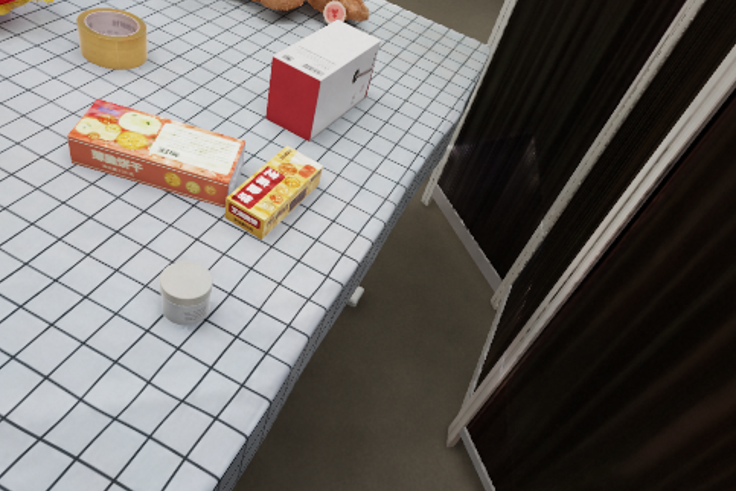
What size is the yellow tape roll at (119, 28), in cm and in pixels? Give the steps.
Actual size ≈ 9.7 cm
Edges: (79, 38), (147, 38)
Apparent size = 147 − 79 = 68 px
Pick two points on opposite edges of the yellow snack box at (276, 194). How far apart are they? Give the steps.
Actual size ≈ 6.7 cm
Edges: (255, 172), (291, 210)
Apparent size = √((291 − 255)² + (210 − 172)²) = 52 px
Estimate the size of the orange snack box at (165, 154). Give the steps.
Actual size ≈ 20.8 cm
Edges: (73, 127), (238, 175)
Apparent size = √((238 − 73)² + (175 − 127)²) = 172 px
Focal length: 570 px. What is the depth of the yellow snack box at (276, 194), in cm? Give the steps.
Depth = focal length × actual size / apparent size = 570 × 6.7 / 52 = 73.4 cm
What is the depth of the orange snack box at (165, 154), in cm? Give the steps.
Depth = focal length × actual size / apparent size = 570 × 20.8 / 172 = 68.9 cm
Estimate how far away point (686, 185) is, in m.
0.788
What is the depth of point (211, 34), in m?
1.018
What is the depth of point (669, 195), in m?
0.814
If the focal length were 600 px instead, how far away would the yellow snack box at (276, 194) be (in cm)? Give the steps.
Depth = focal length × actual size / apparent size = 600 × 6.7 / 52 = 77.3 cm
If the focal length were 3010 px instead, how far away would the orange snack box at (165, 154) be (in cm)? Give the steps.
Depth = focal length × actual size / apparent size = 3010 × 20.8 / 172 = 364.0 cm
